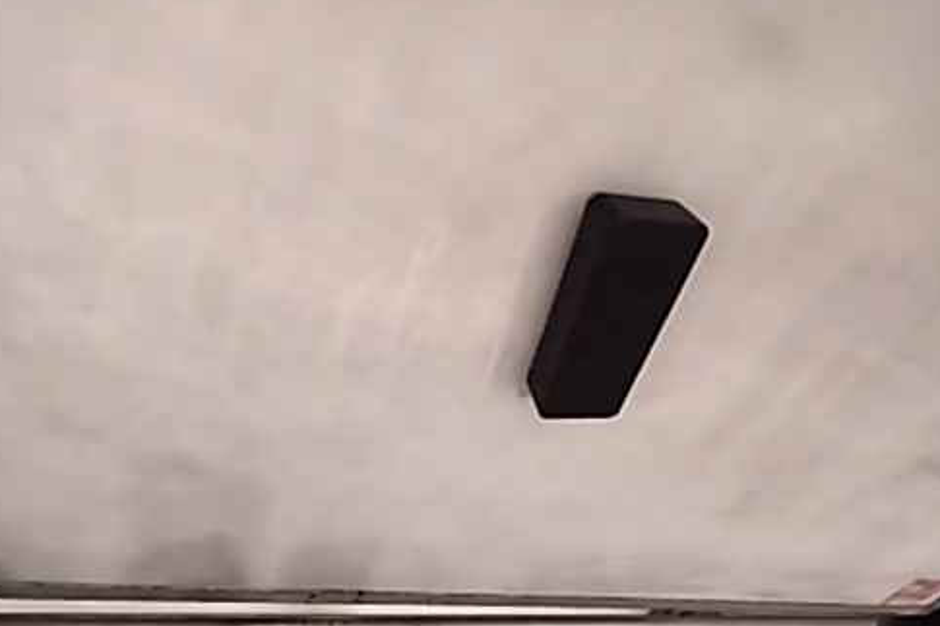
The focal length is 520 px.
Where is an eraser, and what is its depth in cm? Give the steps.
Position in the image: (628, 301)
Opposite edges: (554, 289), (662, 326)
Apparent span = √((662 − 554)² + (326 − 289)²) = 114 px
Real span ≈ 5.6 cm
Distance = focal length × real span ÷ apparent span = 520 × 5.6 ÷ 114 = 25.5 cm
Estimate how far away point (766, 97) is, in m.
0.229
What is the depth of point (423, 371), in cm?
28.5
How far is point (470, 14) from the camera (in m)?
0.187
